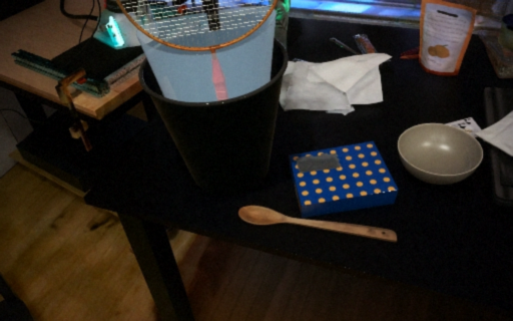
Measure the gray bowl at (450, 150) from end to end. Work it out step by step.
Physical size: about 16.6 cm
Edges: (398, 153), (482, 153)
Size in pixels = 482 - 398 = 84 px
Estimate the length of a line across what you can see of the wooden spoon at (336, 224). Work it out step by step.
Physical size: about 30.3 cm
Edges: (238, 212), (394, 232)
Size in pixels = sqrt((394 - 238)^2 + (232 - 212)^2) = 157 px
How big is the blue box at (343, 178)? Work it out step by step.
Physical size: about 19.4 cm
Edges: (294, 187), (388, 171)
Size in pixels = sqrt((388 - 294)^2 + (187 - 171)^2) = 95 px
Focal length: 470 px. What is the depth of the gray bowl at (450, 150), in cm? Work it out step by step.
Depth = focal length * physical size / size in pixels = 470 * 16.6 / 84 = 92.9 cm
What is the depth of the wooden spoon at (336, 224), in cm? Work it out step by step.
Depth = focal length * physical size / size in pixels = 470 * 30.3 / 157 = 90.7 cm
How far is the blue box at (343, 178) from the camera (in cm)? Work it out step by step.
Depth = focal length * physical size / size in pixels = 470 * 19.4 / 95 = 96.0 cm
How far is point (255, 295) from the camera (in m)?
1.663
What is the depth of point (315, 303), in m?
1.620
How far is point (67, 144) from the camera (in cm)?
210.5
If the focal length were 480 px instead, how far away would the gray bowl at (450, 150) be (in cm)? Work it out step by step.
Depth = focal length * physical size / size in pixels = 480 * 16.6 / 84 = 94.9 cm
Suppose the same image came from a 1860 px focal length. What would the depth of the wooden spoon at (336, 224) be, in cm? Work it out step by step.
Depth = focal length * physical size / size in pixels = 1860 * 30.3 / 157 = 359.0 cm
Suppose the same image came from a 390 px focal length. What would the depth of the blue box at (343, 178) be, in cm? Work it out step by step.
Depth = focal length * physical size / size in pixels = 390 * 19.4 / 95 = 79.6 cm
